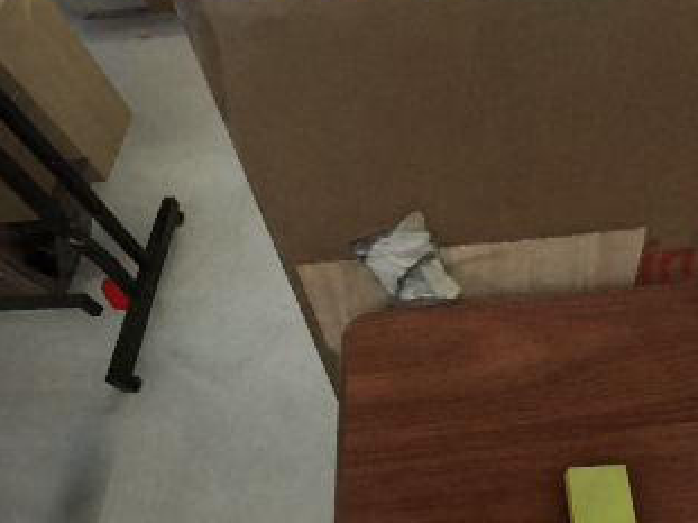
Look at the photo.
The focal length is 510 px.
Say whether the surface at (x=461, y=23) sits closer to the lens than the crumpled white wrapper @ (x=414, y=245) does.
yes
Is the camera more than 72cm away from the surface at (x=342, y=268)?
no
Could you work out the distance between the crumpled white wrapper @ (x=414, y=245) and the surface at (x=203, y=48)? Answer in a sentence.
It comes to 13.6cm.
